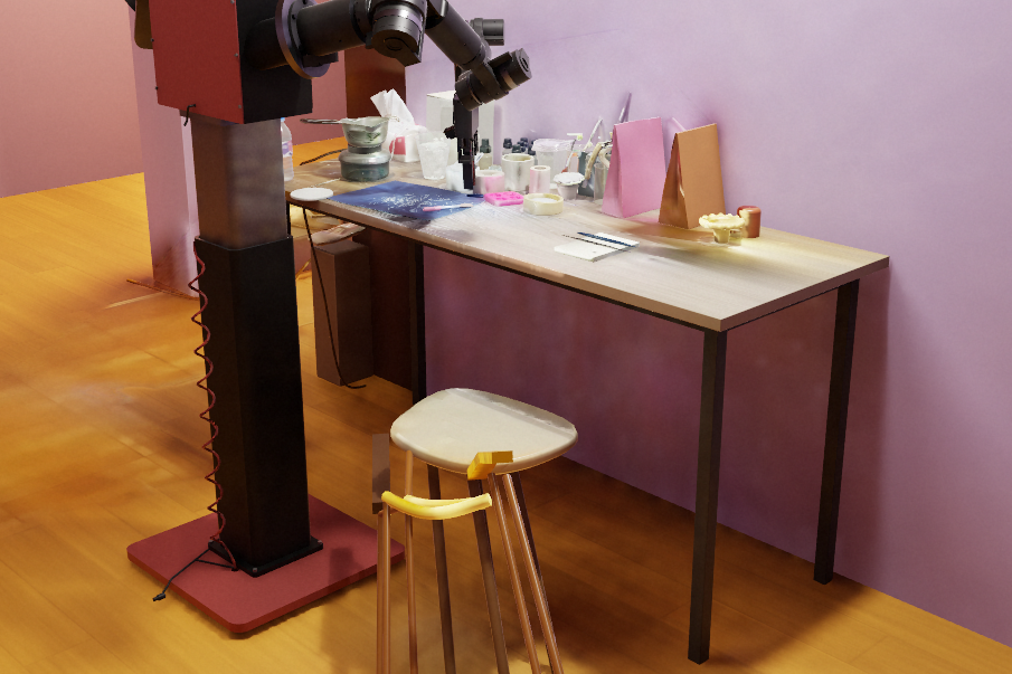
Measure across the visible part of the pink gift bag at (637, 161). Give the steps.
Real span ≈ 22.1 cm
Opposite edges: (630, 216), (644, 119)
Apparent span = √((644 - 630)² + (216 - 119)²) = 98 px
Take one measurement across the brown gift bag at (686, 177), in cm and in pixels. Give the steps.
Real span ≈ 21.2 cm
Opposite edges: (682, 130), (692, 227)
Apparent span = √((692 - 682)² + (227 - 130)²) = 98 px
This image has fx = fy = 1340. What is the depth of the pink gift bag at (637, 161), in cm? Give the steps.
Depth = focal length × real span / apparent span = 1340 × 22.1 / 98 = 302.2 cm
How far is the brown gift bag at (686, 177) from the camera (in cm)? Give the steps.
Depth = focal length × real span / apparent span = 1340 × 21.2 / 98 = 289.9 cm
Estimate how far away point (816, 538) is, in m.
2.95
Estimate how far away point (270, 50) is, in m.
2.51
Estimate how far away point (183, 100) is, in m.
2.70
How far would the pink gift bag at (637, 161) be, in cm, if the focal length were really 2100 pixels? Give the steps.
Depth = focal length × real span / apparent span = 2100 × 22.1 / 98 = 473.6 cm
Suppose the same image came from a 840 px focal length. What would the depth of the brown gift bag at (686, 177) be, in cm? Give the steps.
Depth = focal length × real span / apparent span = 840 × 21.2 / 98 = 181.7 cm
